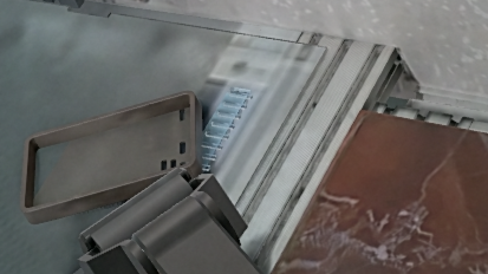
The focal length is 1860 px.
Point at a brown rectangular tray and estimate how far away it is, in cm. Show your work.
Position in the image: (101, 169)
Edges: (21, 183), (201, 132)
Span in pixels = √((201 - 21)² + (183 - 132)²) = 187 px
Actual span ≈ 15.4 cm
Depth = focal length · actual span / span in pixels = 1860 · 15.4 / 187 = 153.2 cm
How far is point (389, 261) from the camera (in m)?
1.394
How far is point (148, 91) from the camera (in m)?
1.577
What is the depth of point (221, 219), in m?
0.951
